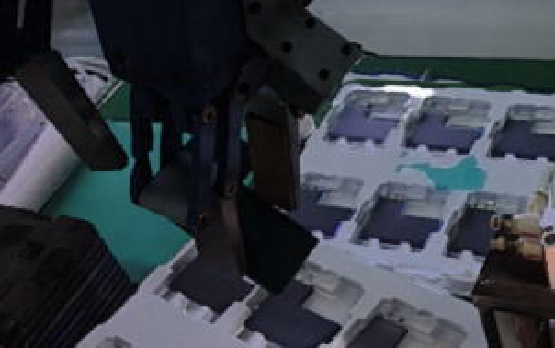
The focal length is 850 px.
At what distance from the camera does pixel (285,13) appear? Answer in a sentence.
Answer:
Pixel (285,13) sits 30.8 centimetres from the camera.
Estimate the camera's range to pixel (10,266). Answer in a sentence.
Answer:
The picture puts pixel (10,266) at a depth of 81.5 centimetres.
What's the depth of pixel (136,297) in this frame? Answer in a sentence.
Answer:
In this image, the depth of pixel (136,297) is roughly 76.4 centimetres.
